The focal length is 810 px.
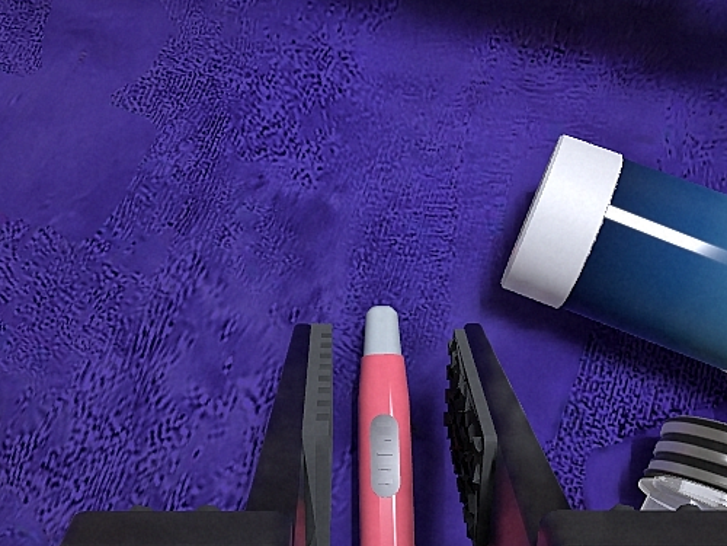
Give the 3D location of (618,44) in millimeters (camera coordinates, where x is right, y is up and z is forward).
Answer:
(63, 56, 203)

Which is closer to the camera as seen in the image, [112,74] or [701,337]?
[701,337]

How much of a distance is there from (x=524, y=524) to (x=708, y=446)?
0.244ft

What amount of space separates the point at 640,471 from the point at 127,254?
5.30 inches

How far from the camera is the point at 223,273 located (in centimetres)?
20.1

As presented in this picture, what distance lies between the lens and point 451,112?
0.698ft

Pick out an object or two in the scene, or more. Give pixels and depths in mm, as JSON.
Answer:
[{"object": "pink utility knife", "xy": [390, 388], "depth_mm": 176}]

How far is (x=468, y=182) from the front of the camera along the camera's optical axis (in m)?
0.208

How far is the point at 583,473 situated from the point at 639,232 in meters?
0.058

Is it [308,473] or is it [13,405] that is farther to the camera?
[13,405]

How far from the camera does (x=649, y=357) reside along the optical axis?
192 millimetres

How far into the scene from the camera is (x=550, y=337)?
194 millimetres

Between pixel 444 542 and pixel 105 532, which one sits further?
pixel 444 542

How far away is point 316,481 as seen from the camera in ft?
0.403

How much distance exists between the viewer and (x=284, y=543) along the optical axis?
8.9 cm

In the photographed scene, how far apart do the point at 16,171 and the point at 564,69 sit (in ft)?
0.478

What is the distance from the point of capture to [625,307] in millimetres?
170

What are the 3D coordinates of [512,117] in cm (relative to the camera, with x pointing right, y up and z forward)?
(3.9, 4.0, 21.3)
